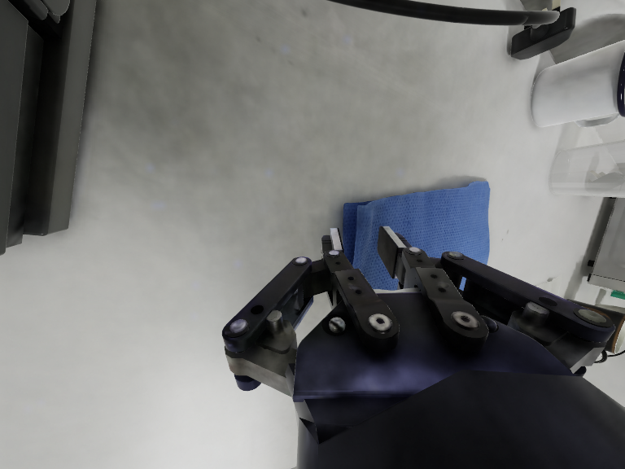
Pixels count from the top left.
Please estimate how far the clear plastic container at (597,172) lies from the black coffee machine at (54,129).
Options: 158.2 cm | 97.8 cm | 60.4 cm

60.4 cm

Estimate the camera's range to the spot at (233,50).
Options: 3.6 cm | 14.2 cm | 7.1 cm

14.2 cm

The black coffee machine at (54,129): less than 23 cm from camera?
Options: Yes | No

Yes

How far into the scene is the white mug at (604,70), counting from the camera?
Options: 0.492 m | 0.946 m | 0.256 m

0.256 m

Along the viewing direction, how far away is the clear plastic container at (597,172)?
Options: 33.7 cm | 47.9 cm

33.7 cm

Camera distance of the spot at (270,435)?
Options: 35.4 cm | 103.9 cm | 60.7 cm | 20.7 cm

20.7 cm

